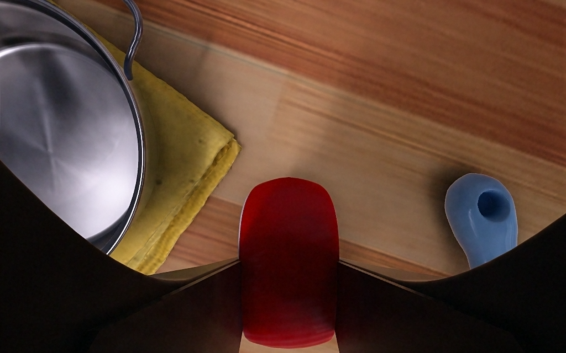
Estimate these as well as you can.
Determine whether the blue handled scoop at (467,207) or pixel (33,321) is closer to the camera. Pretty sure it's pixel (33,321).
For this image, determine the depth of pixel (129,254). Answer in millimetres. It's roughly 136 mm from the lens.
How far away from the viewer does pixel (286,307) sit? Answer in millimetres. That's 97 mm.
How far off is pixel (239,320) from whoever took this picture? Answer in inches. I'd estimate 3.8 in.
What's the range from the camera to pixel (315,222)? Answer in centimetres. Close to 9.8 cm.
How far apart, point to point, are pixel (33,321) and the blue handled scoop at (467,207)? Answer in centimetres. Approximately 13.6 cm.
